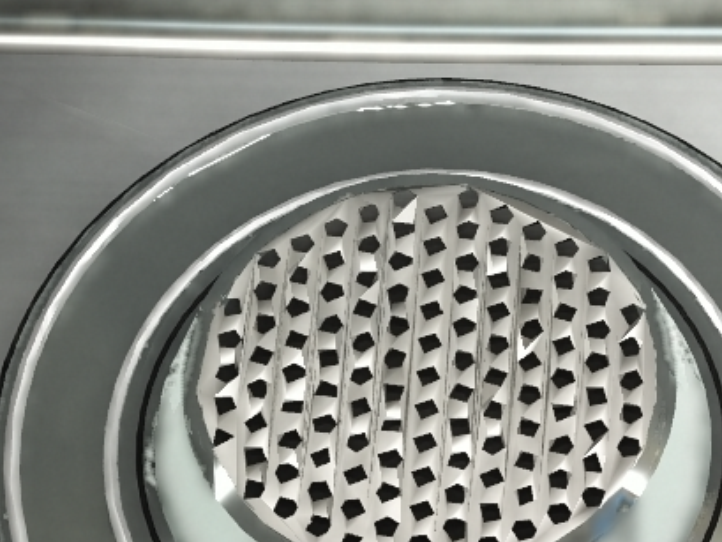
point [235, 475] camera distance ... 22.2 in
measured depth of point [87, 352] ... 23.4 in
real distance point [422, 279] to point [87, 352] ... 1.9 in
point [391, 521] depth estimate ... 22.0 in
point [382, 436] depth ... 22.2 in
distance camera to point [59, 511] ... 22.9 in
